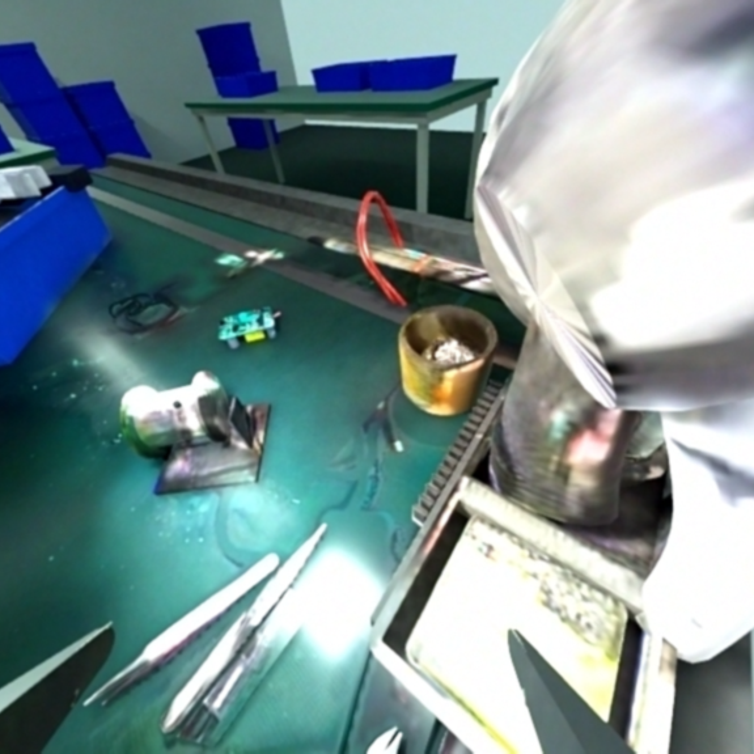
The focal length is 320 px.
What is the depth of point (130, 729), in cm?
16.9
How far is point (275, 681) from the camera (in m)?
0.176
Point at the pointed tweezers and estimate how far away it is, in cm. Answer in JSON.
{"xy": [223, 653], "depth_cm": 18.4}
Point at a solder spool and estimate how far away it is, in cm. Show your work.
Position in the image: (215, 432)
Opposite edges: (192, 386), (205, 489)
Apparent size = √((205 - 192)² + (489 - 386)²) = 104 px
True size ≈ 8.3 cm
Depth = focal length × true size / apparent size = 320 × 8.3 / 104 = 25.5 cm
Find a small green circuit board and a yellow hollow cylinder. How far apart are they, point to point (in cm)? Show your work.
Small green circuit board: pixel (251, 331), depth ≈ 36.1 cm
Yellow hollow cylinder: pixel (454, 359), depth ≈ 27.3 cm
Offset across the image ≈ 21.0 cm
Depth offset = 36.1 - 27.3 = 8.8 cm
Total distance = √(offset across the image² + depth offset²) = √(21.0² + 8.8²) = 22.8 cm
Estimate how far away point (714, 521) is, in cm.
6.9
